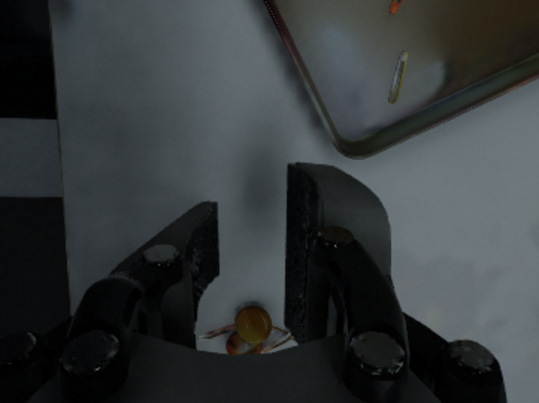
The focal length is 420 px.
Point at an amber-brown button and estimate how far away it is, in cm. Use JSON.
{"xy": [253, 326], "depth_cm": 21.2}
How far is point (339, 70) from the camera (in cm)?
17.2
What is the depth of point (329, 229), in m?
0.094
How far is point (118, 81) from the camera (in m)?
0.176
